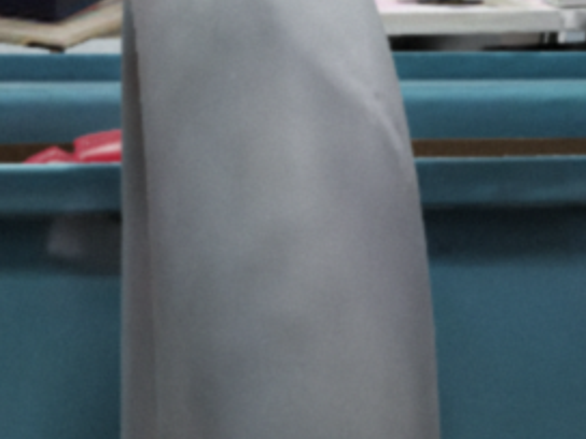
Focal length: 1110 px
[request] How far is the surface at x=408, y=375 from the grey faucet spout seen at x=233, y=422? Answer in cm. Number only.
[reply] 1.1
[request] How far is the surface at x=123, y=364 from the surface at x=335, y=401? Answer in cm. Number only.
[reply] 9.4
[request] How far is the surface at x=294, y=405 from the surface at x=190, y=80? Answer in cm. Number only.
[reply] 2.3
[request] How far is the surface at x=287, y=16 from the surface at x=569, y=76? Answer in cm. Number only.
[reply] 22.9
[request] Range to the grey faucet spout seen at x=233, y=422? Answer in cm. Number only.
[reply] 6.9
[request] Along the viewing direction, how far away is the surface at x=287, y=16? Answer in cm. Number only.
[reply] 7.7
